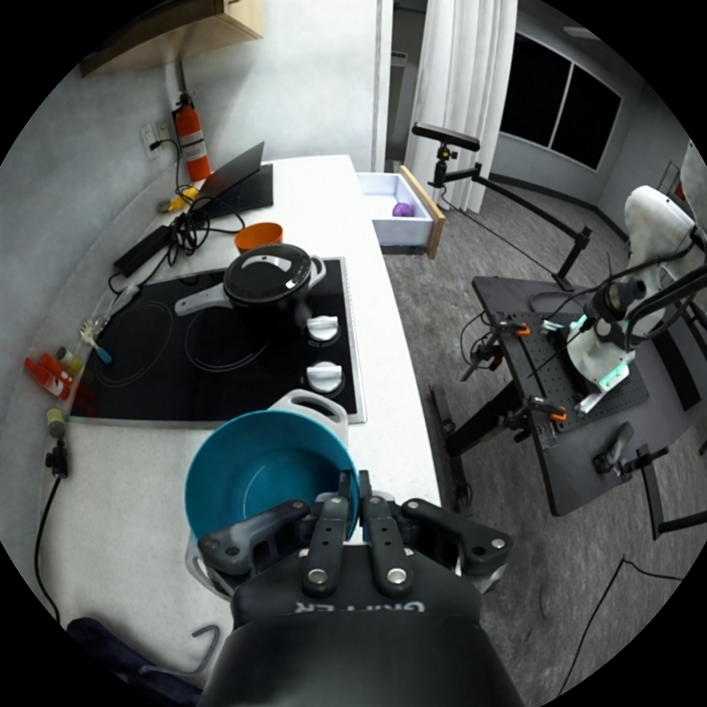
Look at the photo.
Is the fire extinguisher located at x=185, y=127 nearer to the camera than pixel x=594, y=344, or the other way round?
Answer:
pixel x=594, y=344
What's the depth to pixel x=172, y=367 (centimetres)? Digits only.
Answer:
33.3
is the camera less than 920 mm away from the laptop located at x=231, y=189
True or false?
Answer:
true
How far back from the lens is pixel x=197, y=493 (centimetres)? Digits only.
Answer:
15.0
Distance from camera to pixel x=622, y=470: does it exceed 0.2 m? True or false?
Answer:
true
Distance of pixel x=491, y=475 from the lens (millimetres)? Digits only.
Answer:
1066
